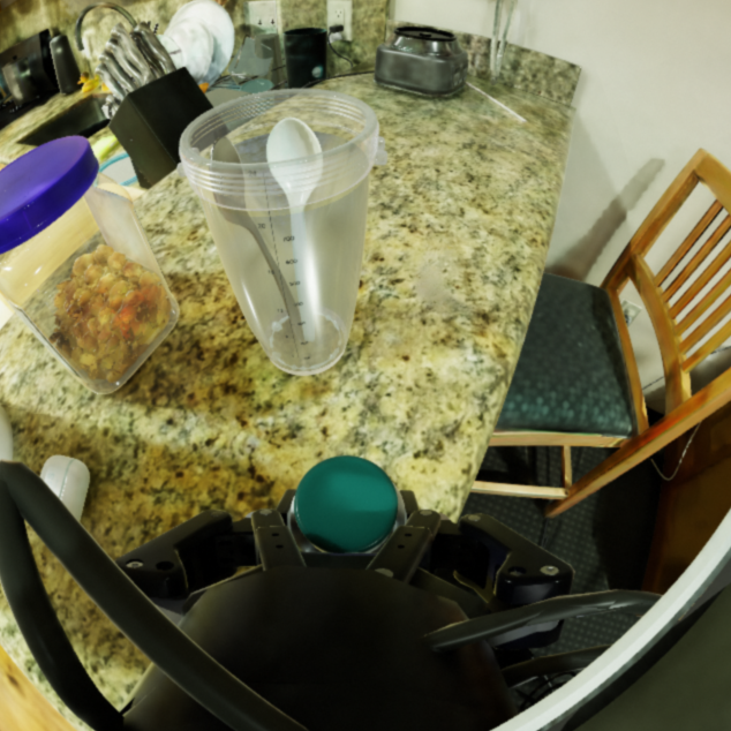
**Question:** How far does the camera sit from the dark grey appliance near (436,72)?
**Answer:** 58.2 centimeters.

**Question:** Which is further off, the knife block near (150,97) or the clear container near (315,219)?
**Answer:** The knife block.

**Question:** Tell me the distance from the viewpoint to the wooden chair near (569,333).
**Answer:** 74.7 centimeters.

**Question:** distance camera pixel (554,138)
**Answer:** 57.1 centimeters.

